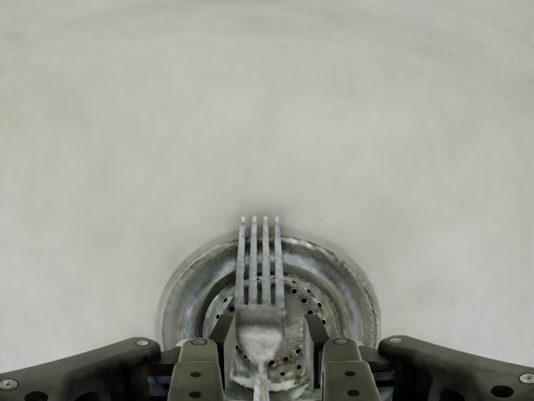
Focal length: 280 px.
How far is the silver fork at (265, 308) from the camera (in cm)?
14.6
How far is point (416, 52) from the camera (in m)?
0.128
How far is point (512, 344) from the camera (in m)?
0.119
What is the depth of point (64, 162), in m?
0.128
